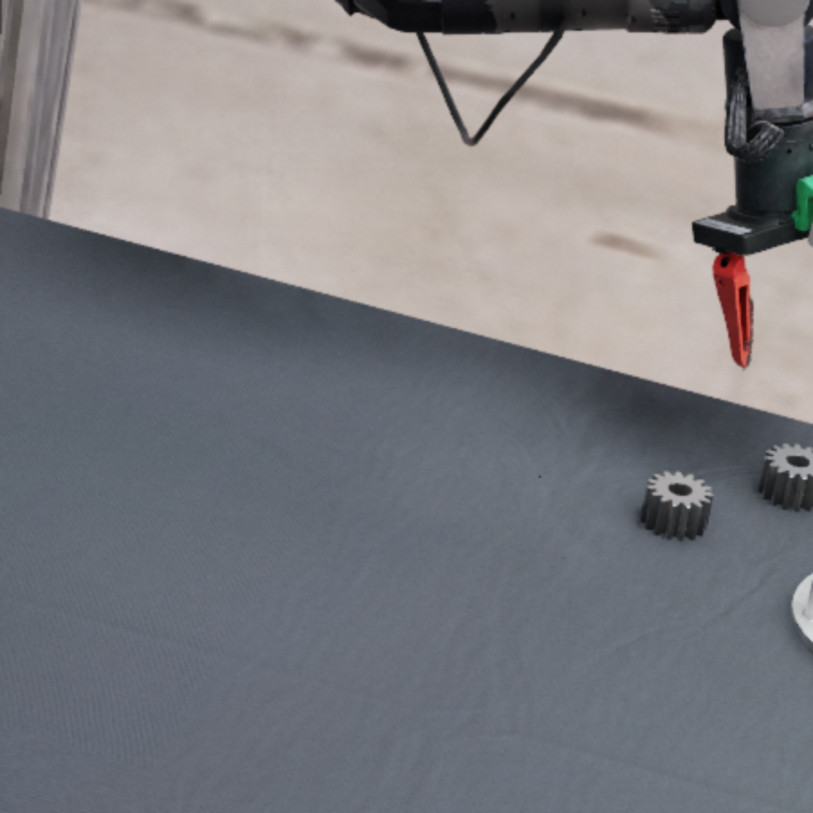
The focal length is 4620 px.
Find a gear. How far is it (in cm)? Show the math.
Location: (788, 487)
Endpoints: (787, 510), (800, 448)
Apparent size = √((800 − 787)² + (510 − 448)²) = 63 px
Physical size ≈ 4.2 cm
Distance = focal length × physical size / apparent size = 4620 × 4.2 / 63 = 308.0 cm
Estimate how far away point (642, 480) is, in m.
2.947
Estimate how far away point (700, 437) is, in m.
3.006
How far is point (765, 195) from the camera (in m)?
2.862
